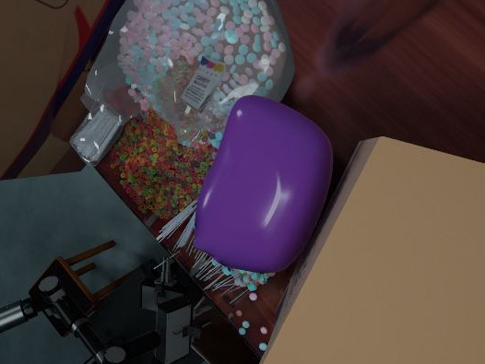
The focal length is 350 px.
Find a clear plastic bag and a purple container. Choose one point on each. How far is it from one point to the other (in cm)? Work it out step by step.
Clear plastic bag: at (259, 17), depth ≈ 81.1 cm
Purple container: at (288, 177), depth ≈ 66.0 cm
Difference across the image ≈ 38.6 cm
Depth difference = 81.1 - 66.0 = 15.1 cm
Distance = sqrt(difference across the image^2 + depth difference^2) = sqrt(38.6^2 + 15.1^2) = 41.4 cm
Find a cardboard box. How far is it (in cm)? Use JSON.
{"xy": [437, 335], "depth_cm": 45.3}
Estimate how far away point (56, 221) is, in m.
2.203
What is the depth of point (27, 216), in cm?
229.0
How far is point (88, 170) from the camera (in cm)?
205.7
